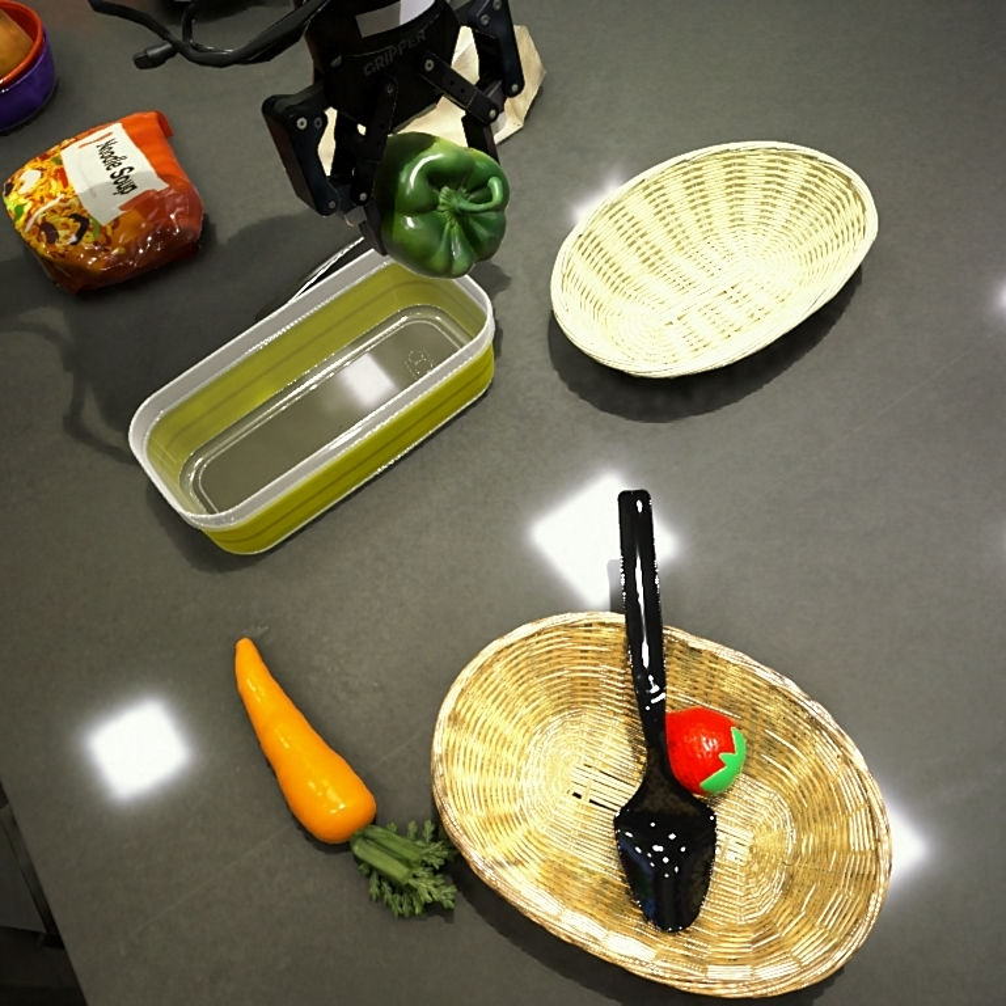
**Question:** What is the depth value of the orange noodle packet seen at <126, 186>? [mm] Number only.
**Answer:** 745

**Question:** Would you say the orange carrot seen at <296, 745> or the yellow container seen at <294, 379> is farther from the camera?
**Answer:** yellow container

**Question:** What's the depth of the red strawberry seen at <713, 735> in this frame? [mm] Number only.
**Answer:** 479

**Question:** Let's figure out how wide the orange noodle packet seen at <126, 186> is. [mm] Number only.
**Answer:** 134

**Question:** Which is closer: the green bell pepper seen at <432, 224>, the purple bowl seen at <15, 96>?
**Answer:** green bell pepper

